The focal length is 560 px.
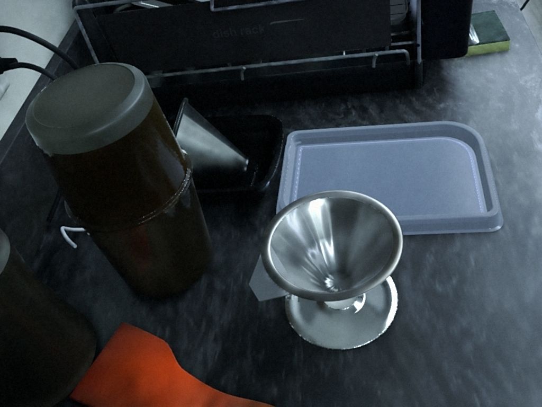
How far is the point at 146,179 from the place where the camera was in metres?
0.440

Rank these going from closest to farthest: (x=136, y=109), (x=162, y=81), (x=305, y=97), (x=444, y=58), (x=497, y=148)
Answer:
(x=136, y=109)
(x=497, y=148)
(x=444, y=58)
(x=305, y=97)
(x=162, y=81)

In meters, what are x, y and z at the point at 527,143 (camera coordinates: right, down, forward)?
(0.275, -0.064, 0.594)

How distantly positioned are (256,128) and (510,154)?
28.1cm

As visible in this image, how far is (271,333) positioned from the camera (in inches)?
19.39

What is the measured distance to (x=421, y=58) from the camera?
65.9cm

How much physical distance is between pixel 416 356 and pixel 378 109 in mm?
331

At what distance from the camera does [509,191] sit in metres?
0.554

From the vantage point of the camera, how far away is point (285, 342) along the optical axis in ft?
1.588

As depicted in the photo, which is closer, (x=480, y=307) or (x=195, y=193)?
(x=480, y=307)

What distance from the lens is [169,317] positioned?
525 mm

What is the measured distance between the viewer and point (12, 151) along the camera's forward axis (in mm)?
588

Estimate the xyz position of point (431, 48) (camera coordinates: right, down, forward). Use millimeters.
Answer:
(186, -180, 646)

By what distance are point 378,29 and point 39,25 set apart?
1.351ft

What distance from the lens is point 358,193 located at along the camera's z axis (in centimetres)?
47.3

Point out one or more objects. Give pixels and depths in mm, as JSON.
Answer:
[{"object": "brown canister", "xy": [91, 140], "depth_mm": 400}, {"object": "footed metal cone", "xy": [354, 242], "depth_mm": 477}]

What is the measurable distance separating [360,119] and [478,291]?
271mm

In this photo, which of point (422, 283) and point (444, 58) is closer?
point (422, 283)
